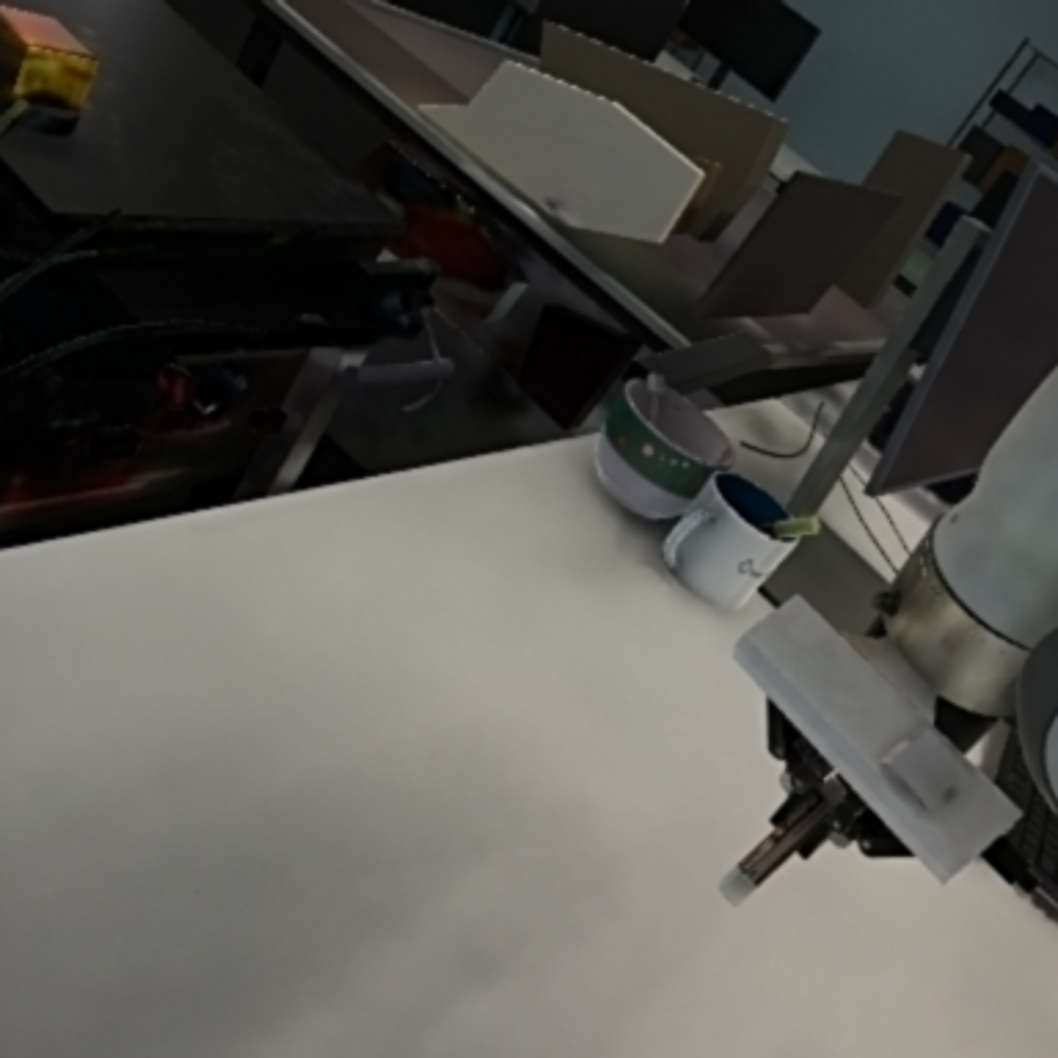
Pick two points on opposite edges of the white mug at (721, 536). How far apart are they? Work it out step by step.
Physical size ≈ 9.8 cm
Endpoints: (686, 510), (769, 572)
Apparent size = sqrt((769 - 686)^2 + (572 - 510)^2) = 104 px
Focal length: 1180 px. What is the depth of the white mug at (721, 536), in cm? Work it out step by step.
Distance from the camera = focal length * physical size / apparent size = 1180 * 9.8 / 104 = 111.2 cm
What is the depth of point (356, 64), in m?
2.06
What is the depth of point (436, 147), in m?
2.00
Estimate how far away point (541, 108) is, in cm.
198.8
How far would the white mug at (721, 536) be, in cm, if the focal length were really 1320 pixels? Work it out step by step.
Distance from the camera = focal length * physical size / apparent size = 1320 * 9.8 / 104 = 124.4 cm
